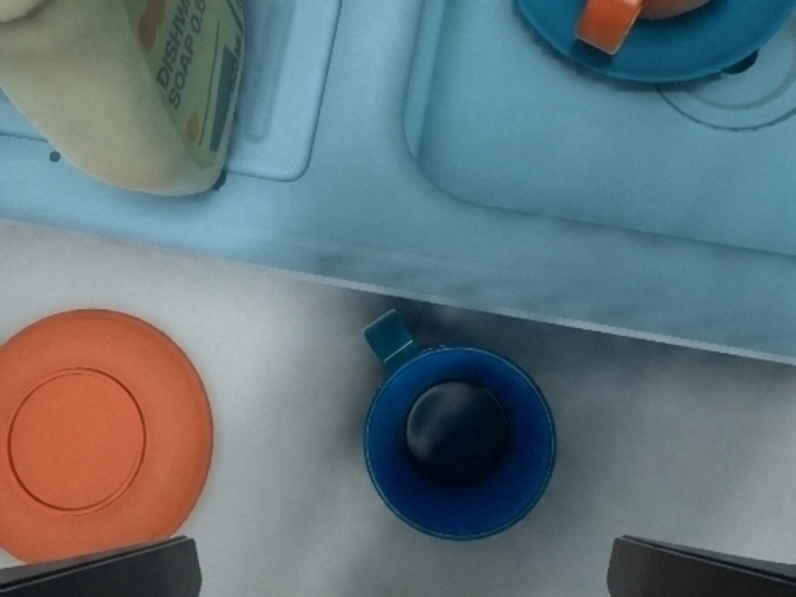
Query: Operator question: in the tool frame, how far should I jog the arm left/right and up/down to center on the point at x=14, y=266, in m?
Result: 0.150 to the left and 0.016 down
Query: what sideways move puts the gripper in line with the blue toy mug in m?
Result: 0.009 to the right
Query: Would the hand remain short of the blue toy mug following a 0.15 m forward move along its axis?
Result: no
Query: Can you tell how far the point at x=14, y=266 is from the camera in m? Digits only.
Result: 0.271
